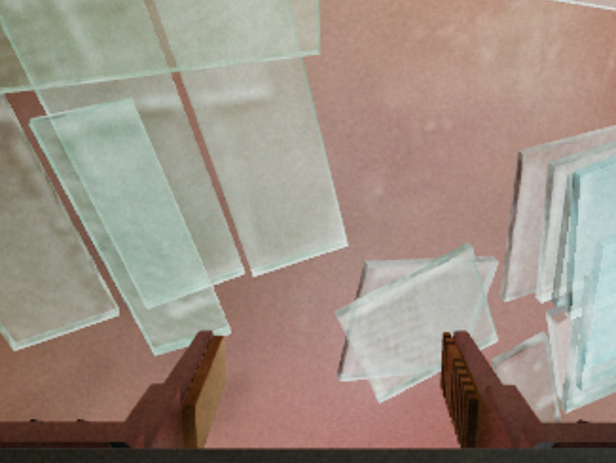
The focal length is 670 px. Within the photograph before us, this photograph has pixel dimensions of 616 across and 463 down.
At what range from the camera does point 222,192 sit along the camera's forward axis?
7.50 inches

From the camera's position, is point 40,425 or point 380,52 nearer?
point 40,425

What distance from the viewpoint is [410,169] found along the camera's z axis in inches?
8.03

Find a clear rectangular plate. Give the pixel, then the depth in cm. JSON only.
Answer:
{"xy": [525, 203], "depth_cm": 21.8}

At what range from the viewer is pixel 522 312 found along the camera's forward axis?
0.829ft

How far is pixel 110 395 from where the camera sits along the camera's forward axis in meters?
0.218

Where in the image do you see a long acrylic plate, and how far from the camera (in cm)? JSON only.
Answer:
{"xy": [162, 285], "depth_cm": 19.1}

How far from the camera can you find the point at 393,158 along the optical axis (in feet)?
0.656

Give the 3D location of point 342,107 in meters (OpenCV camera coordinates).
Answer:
(0.010, -0.035, 0.187)

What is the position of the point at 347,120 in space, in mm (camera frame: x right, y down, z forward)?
(11, -31, 189)

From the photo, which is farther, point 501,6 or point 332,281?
point 332,281

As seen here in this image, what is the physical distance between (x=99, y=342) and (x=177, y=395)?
0.077 meters

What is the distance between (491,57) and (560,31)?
0.022 meters

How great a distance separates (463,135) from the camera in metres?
0.203

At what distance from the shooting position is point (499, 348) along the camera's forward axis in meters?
0.260

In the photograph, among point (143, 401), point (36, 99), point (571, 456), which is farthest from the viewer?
point (36, 99)

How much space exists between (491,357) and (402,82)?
0.127 m

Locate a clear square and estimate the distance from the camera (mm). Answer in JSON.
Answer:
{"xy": [398, 331], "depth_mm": 227}

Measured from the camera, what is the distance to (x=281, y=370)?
23.4 cm
